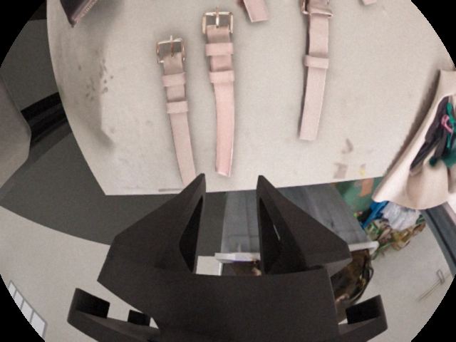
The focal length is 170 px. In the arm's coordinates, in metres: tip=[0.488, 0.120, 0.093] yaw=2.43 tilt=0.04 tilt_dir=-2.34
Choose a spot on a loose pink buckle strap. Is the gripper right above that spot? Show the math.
Loose pink buckle strap: pixel (223, 102)
Where the gripper would land: (231, 137)
Offset right in the image ~ -0.009 m
Offset up in the image ~ 0.035 m
Image right, in the arm's axes = (cos(yaw), sin(yaw)) = (cos(2.43), sin(2.43)) = (-0.757, 0.653)
Image up, in the arm's axes = (-sin(yaw), cos(yaw)) = (-0.653, -0.757)
Move = offset right * image right + offset up * image up = -0.009 * (-0.757, 0.653) + 0.035 * (-0.653, -0.757) = (-0.016, -0.032) m
Goal = tip + move = (0.488, 0.120) + (-0.016, -0.032) = (0.472, 0.088) m
Length of the move = sqrt((-0.016)**2 + (-0.032)**2) = 0.036 m
Lined up (within 0.02 m)? 0.036 >= 0.02, so no
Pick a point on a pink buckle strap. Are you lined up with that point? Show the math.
Pink buckle strap: pixel (311, 104)
Where the gripper would land: (231, 137)
Offset right in the image ~ 0.078 m
Offset up in the image ~ 0.042 m
Image right, in the arm's axes = (cos(yaw), sin(yaw)) = (cos(2.43), sin(2.43)) = (-0.757, 0.653)
Image up, in the arm's axes = (-sin(yaw), cos(yaw)) = (-0.653, -0.757)
Move = offset right * image right + offset up * image up = 0.078 * (-0.757, 0.653) + 0.042 * (-0.653, -0.757) = (-0.086, 0.019) m
Goal = tip + move = (0.488, 0.120) + (-0.086, 0.019) = (0.402, 0.139) m
Length of the move = sqrt((-0.086)**2 + 0.019**2) = 0.088 m
Lined up (within 0.02 m)? 0.088 >= 0.02, so no
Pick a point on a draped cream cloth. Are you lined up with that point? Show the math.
Draped cream cloth: pixel (418, 189)
Where the gripper would land: (231, 137)
Offset right in the image ~ 0.337 m
Offset up in the image ~ -0.046 m
Image right, in the arm's axes = (cos(yaw), sin(yaw)) = (cos(2.43), sin(2.43)) = (-0.757, 0.653)
Image up, in the arm's axes = (-sin(yaw), cos(yaw)) = (-0.653, -0.757)
Move = offset right * image right + offset up * image up = 0.337 * (-0.757, 0.653) + (-0.046) * (-0.653, -0.757) = (-0.225, 0.255) m
Goal = tip + move = (0.488, 0.120) + (-0.225, 0.255) = (0.263, 0.375) m
Length of the move = sqrt((-0.225)**2 + 0.255**2) = 0.340 m
Lined up (within 0.02 m)? 0.340 >= 0.02, so no
